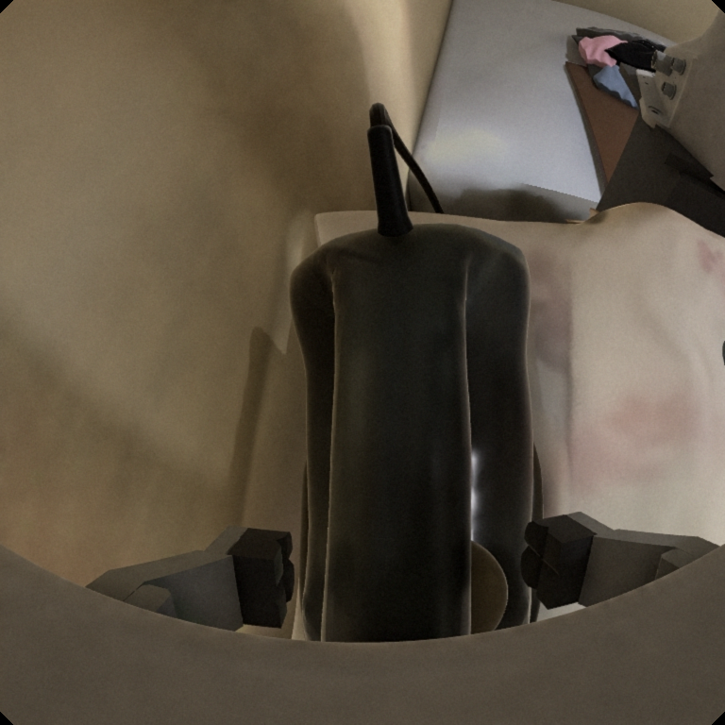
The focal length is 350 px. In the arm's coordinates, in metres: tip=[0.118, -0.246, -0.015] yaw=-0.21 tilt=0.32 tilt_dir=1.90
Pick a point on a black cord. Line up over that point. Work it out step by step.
Black cord: at (375, 113)
Spot straight below the gripper: (413, 549)
Error right in the picture ~ -0.003 m
Error up in the picture ~ 0.136 m
Picture right, in the arm's axes = (cos(yaw), sin(yaw)) = (cos(-0.21), sin(-0.21)) = (0.978, -0.208)
Picture up, in the arm's axes = (-sin(yaw), cos(yaw)) = (0.208, 0.978)
Move = error right * picture right + error up * picture up = -0.003 * (0.978, -0.208) + 0.136 * (0.208, 0.978) = (0.025, 0.134) m
New position = tip + move = (0.118, -0.246) + (0.025, 0.134) = (0.143, -0.112) m
Distance to move = sqrt(0.025**2 + 0.134**2) = 0.136 m
Already lined up (within 0.02 m)? 0.136 >= 0.02, so no
